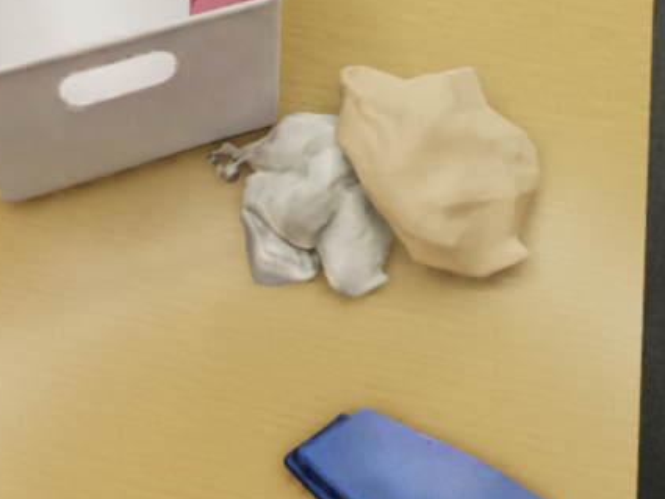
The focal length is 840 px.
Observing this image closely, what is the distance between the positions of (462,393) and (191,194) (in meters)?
0.288

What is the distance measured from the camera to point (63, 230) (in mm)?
717

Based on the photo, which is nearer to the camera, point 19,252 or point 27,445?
point 27,445

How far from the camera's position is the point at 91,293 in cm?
68.3

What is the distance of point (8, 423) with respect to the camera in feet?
2.052

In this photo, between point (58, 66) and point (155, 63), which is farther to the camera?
point (155, 63)

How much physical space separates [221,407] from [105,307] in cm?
13.0

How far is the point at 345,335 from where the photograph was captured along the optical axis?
2.152 feet

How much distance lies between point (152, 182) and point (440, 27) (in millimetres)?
328

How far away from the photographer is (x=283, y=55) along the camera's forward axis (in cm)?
82.2

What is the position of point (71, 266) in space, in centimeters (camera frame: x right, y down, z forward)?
(-21.4, 1.4, 69.7)

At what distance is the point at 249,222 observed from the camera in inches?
27.95

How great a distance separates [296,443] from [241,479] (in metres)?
0.046

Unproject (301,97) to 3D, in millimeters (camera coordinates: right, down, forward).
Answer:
(-29, -143, 792)

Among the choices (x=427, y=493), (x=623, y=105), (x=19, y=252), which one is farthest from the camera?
(x=623, y=105)

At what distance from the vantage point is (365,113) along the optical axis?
26.81 inches

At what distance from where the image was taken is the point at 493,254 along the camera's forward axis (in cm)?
66.8
